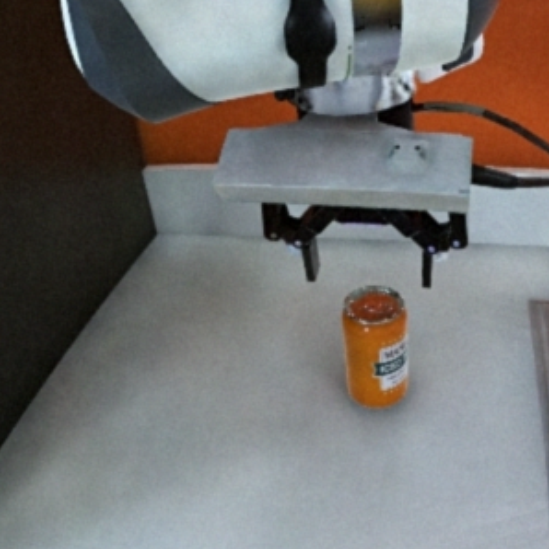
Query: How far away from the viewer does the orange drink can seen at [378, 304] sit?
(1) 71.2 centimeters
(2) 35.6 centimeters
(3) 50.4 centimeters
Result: 3
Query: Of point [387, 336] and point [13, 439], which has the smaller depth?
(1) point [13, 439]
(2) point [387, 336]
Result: 2
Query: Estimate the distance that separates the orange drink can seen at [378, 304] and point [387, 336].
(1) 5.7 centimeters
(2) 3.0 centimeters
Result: 2
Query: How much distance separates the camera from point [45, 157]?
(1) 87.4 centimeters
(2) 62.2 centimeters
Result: 2
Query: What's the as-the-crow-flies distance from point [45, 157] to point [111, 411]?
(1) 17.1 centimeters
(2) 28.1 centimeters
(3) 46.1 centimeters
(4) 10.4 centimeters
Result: 2
